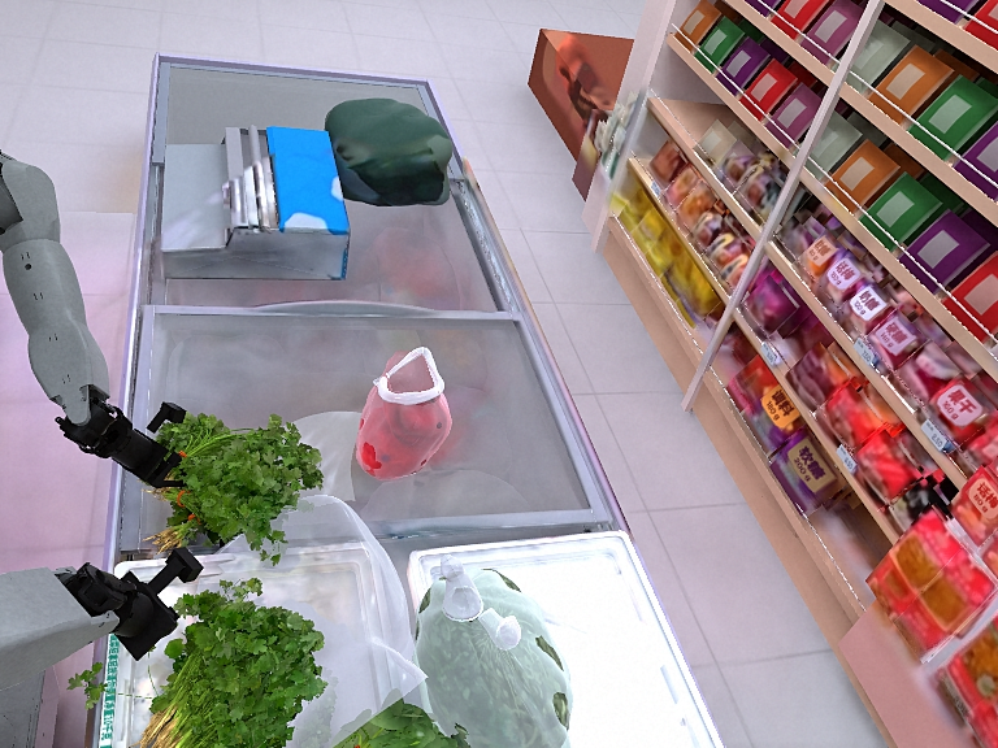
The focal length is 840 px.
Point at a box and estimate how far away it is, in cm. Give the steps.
Position in the image: (228, 222)
Edges: (162, 201), (344, 203)
Size in pixels = √((344 - 162)² + (203 - 201)²) = 182 px
Actual size ≈ 46.2 cm
Distance from the camera = focal length × actual size / size in pixels = 840 × 46.2 / 182 = 213.2 cm
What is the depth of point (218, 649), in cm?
120.0
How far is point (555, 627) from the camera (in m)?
1.520
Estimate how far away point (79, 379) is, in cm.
133.6
